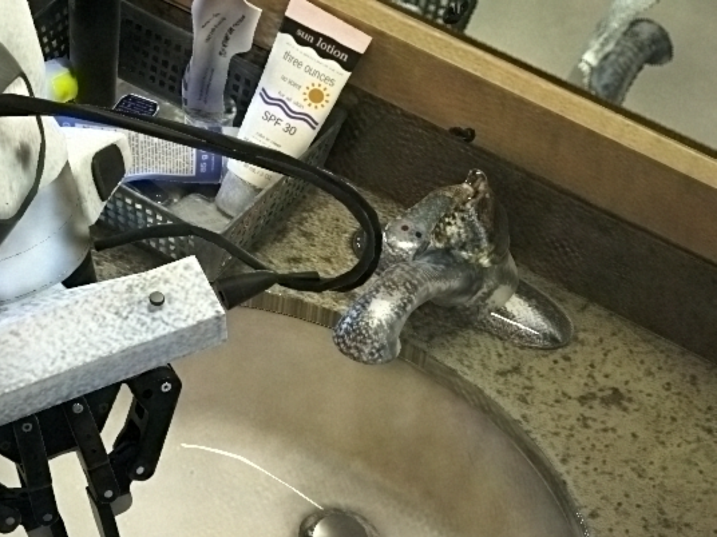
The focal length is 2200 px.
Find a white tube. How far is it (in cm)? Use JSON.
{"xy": [309, 70], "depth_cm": 142.5}
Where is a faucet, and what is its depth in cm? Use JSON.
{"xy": [455, 214], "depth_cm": 136.6}
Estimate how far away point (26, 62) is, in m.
0.943
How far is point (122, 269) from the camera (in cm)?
144.0
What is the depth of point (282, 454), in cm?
151.7
